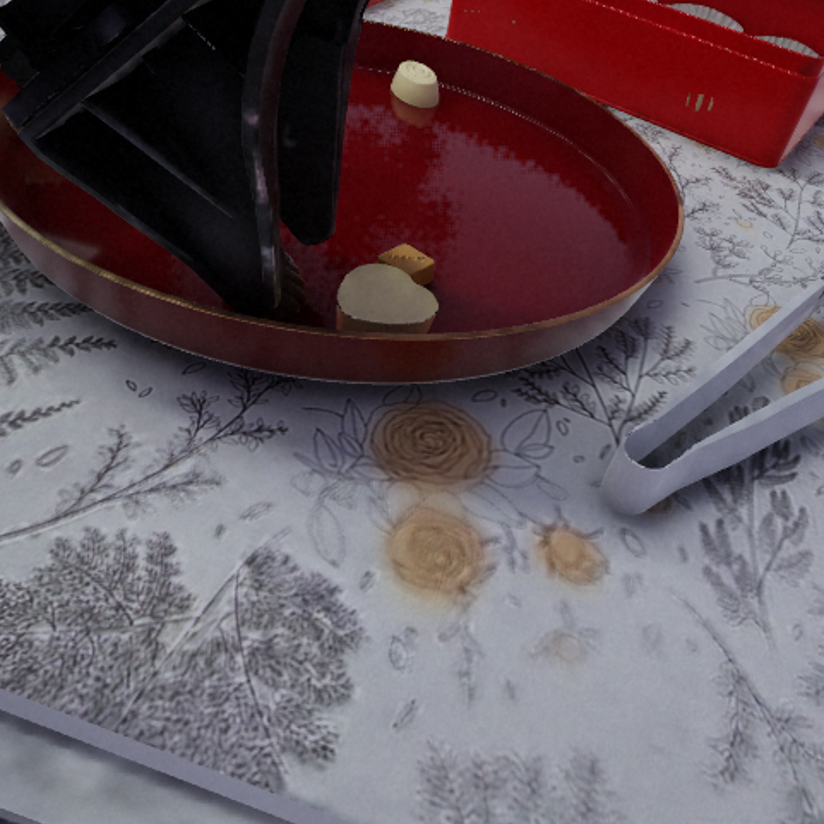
Estimate depth: the red box @ (655, 47).
About 46.1 centimeters.

Wider than 1.7 centimeters? I mean the cream chocolate @ (406, 79). Write 1 for yes and 0 for no.
1

